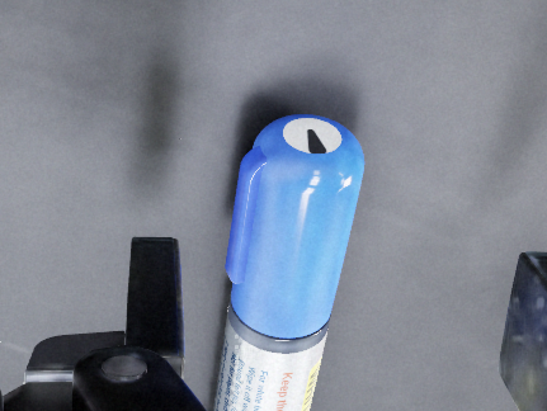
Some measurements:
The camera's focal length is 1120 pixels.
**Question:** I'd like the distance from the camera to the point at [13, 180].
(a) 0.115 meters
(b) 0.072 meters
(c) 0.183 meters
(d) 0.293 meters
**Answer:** c

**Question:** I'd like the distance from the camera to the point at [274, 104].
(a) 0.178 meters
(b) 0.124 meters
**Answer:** a

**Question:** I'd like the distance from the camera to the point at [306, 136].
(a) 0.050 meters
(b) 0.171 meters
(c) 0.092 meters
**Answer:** b

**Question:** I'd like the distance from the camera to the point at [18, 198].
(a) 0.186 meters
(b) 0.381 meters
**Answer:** a

